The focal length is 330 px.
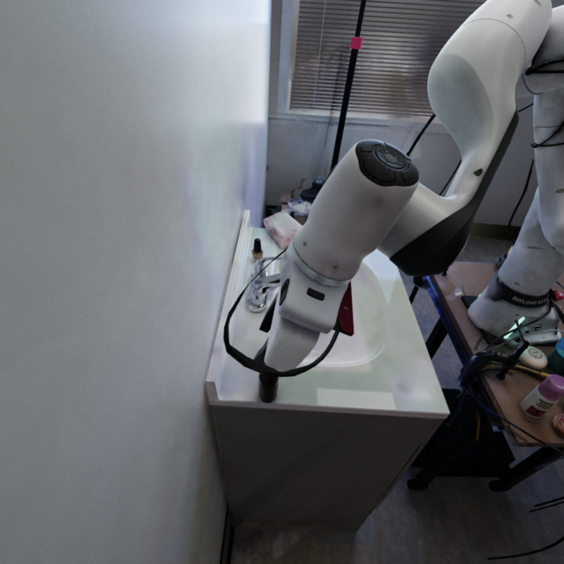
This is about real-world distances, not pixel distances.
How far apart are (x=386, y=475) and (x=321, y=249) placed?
76.0cm

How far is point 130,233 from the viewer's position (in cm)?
25.5

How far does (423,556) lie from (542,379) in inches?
33.85

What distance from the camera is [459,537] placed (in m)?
1.22

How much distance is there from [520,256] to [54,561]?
2.960 ft

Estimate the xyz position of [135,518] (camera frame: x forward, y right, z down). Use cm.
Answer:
(30.0, -13.4, 21.5)

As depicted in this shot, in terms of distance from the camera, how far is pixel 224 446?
76.8 centimetres

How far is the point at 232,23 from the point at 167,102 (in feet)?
1.55

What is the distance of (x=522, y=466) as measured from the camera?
3.891 feet

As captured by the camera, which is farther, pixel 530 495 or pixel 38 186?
pixel 530 495

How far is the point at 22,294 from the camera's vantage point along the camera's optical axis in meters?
0.15

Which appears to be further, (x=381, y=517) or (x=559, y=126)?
(x=381, y=517)

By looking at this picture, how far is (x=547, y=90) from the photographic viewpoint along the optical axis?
521 mm

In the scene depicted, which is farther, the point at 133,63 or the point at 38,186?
the point at 133,63

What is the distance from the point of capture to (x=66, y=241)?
0.585 ft

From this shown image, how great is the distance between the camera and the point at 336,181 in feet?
1.06

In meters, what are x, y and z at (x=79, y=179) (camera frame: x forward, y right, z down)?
(0.186, -0.114, -0.058)
